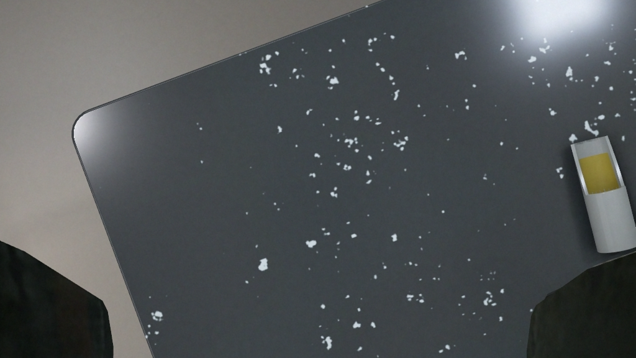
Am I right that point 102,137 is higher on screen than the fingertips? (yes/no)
Yes.
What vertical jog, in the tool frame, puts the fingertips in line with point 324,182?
The up/down move of the end effector in its own frame that lines it up with point 324,182 is 11.3 cm down.
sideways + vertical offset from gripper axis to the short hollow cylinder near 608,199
You'd move 14.8 cm right and 11.2 cm down.
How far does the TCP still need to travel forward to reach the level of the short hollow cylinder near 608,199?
I'd say 24.3 cm.
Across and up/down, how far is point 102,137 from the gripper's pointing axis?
The in-plane displacement from the gripper axis to point 102,137 amounts to 11.5 cm left and 9.1 cm down.
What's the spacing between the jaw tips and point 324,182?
My estimate: 28.8 cm.
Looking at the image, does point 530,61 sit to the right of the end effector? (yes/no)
Yes.
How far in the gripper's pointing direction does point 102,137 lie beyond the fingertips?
Approximately 27.5 cm.
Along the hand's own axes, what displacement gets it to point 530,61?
Go 11.4 cm right, 5.5 cm down and 29.4 cm forward.
